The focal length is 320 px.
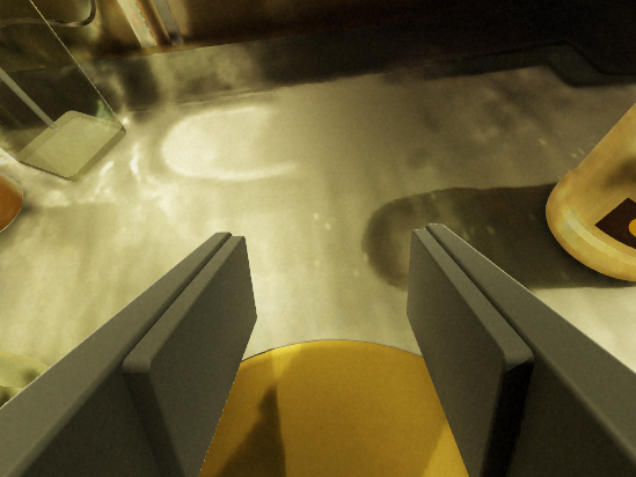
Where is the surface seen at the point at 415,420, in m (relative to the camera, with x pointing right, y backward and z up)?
(0.018, -0.056, -0.033)

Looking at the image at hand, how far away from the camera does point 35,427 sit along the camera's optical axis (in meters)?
0.026

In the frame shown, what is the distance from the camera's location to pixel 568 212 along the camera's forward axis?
0.222m

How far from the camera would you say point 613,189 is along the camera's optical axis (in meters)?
0.187

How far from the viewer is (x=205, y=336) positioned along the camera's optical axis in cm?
4.8

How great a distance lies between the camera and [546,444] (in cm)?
2.9

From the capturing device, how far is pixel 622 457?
0.021m

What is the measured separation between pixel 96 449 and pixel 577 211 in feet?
0.903

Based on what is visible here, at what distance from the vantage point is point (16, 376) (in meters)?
0.181

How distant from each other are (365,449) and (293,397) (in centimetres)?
1.6

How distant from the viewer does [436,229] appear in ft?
0.214

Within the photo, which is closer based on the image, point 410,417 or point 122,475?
point 122,475

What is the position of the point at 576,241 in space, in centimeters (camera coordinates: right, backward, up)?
(18.3, -21.9, -0.2)

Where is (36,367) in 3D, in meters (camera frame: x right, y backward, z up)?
(-0.175, -0.198, -0.081)

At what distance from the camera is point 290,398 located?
0.194 feet

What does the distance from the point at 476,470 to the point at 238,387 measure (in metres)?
0.042

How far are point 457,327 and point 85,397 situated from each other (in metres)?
0.044

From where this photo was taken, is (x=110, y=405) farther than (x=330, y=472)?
No

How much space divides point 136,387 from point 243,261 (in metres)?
0.037

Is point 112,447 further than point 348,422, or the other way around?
point 348,422
